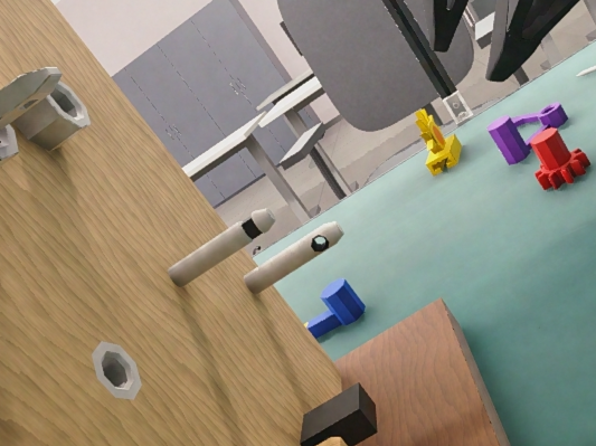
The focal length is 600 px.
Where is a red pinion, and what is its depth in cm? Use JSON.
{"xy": [560, 170], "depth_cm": 37.8}
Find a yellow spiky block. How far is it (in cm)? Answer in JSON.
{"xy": [447, 151], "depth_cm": 54.2}
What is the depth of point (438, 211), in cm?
47.1
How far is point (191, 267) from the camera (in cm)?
19.8
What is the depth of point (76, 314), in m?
0.147
